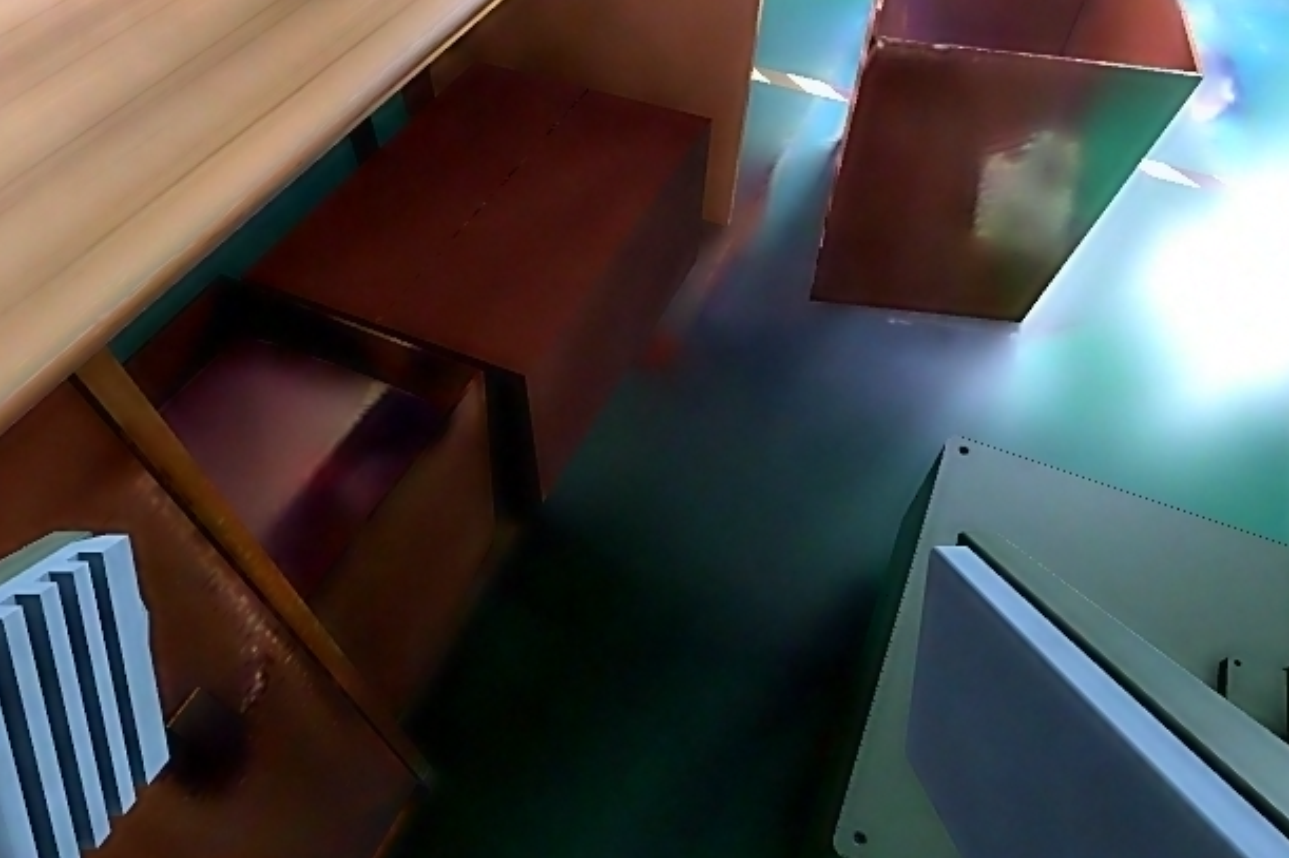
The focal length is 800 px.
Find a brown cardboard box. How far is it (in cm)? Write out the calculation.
Pixel: (1005, 93)
Edges: (861, 60), (1170, 124)
Apparent span = sqrt((1170 - 861)**2 + (124 - 60)**2) = 316 px
Real span ~ 38.8 cm
Depth = focal length * real span / apparent span = 800 * 38.8 / 316 = 98.2 cm
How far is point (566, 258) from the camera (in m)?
1.094
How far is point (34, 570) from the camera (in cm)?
6.6
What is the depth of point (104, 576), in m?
0.070
